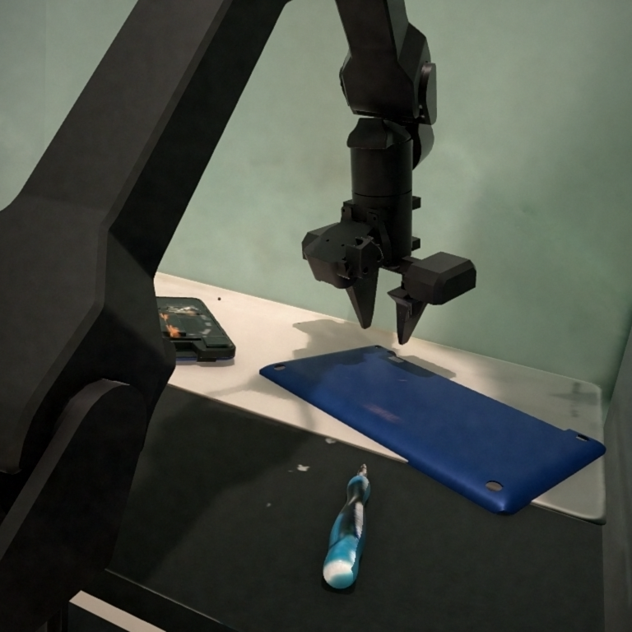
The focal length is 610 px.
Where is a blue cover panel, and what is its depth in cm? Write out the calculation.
Position in the image: (429, 425)
Opposite edges: (282, 361), (559, 483)
Span in the image = sqrt((559 - 282)^2 + (483 - 361)^2) = 303 px
Actual span: about 25.4 cm
Depth = focal length * actual span / span in the image = 610 * 25.4 / 303 = 51.1 cm
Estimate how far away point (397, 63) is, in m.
0.47
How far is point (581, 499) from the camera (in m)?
0.42
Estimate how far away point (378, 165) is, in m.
0.54
